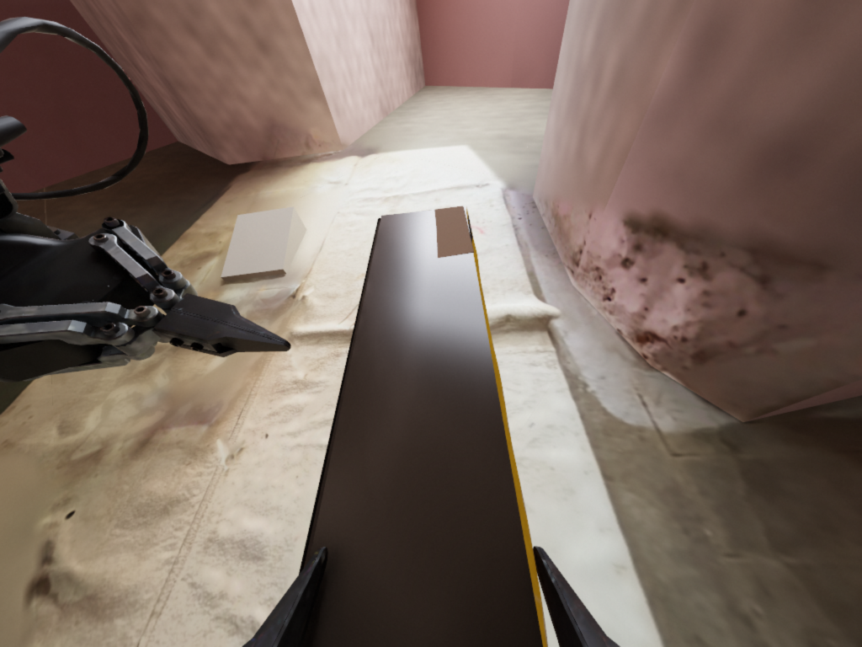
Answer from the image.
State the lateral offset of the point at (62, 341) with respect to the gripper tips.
left: 17.1 cm
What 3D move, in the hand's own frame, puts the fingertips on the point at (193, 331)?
left: 12.3 cm / up: 7.4 cm / forward: 4.5 cm
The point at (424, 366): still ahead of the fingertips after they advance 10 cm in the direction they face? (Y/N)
N
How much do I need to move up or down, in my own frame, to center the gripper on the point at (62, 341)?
up: 7.2 cm
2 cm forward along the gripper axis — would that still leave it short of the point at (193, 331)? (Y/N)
Y
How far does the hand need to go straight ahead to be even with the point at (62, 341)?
approx. 3.1 cm
